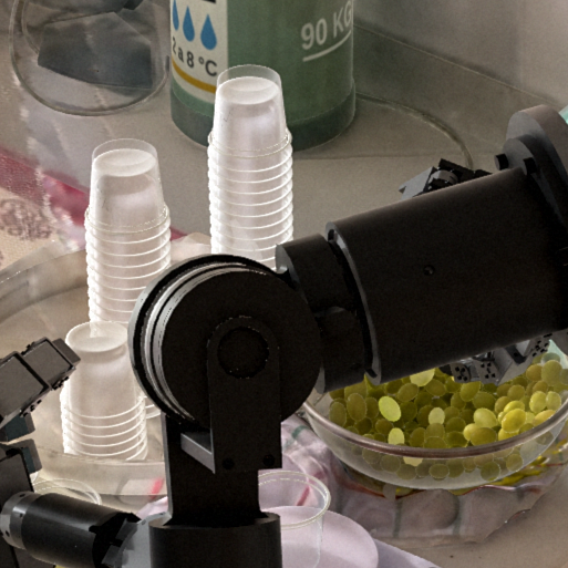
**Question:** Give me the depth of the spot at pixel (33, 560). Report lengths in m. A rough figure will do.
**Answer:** roughly 2.1 m

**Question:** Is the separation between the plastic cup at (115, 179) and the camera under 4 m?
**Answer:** yep

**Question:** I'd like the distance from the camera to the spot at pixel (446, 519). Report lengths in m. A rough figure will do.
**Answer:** roughly 2.5 m

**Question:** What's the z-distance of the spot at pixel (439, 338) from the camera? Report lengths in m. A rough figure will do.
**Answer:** roughly 1.7 m

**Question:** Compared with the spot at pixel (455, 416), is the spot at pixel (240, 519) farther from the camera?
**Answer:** nope

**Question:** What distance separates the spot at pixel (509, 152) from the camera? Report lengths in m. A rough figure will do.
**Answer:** roughly 1.8 m

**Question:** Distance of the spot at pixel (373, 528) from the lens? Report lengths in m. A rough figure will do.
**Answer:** roughly 2.5 m

